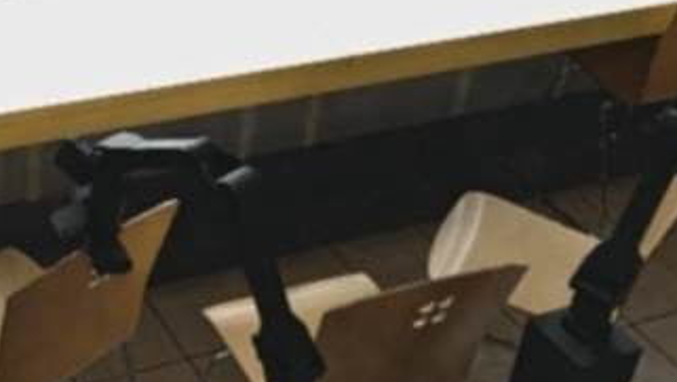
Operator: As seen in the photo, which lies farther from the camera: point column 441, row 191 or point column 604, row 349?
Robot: Between point column 604, row 349 and point column 441, row 191, the one that lies farther from the camera is point column 441, row 191.
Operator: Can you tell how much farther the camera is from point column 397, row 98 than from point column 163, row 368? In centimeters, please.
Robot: Relative to the camera, point column 397, row 98 is deeper than point column 163, row 368 by 72 centimetres.
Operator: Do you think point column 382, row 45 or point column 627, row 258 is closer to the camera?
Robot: Of point column 627, row 258 and point column 382, row 45, the one nearer the lens is point column 627, row 258.
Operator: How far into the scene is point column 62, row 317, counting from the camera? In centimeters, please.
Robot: Point column 62, row 317 is at a depth of 217 centimetres.
